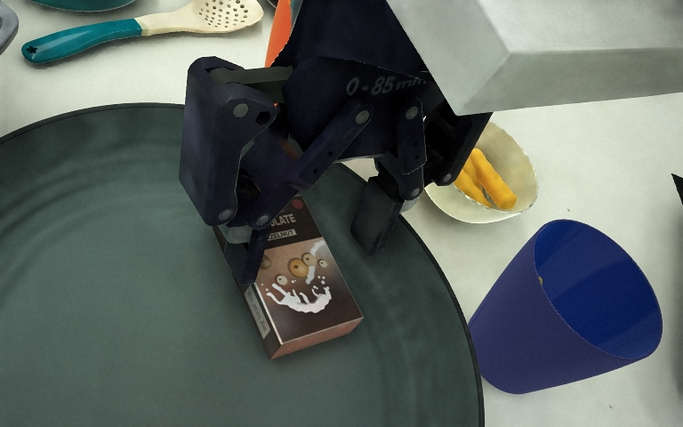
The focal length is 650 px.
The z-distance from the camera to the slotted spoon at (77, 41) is 36.0 cm.
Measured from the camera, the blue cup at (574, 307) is 36.7 cm away.
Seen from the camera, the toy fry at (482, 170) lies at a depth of 42.2 cm.
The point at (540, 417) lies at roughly 35.9 cm from the camera.
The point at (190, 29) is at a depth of 41.2 cm.
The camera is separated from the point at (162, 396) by 27.1 cm.
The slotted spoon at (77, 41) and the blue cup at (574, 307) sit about 31.5 cm from each other.
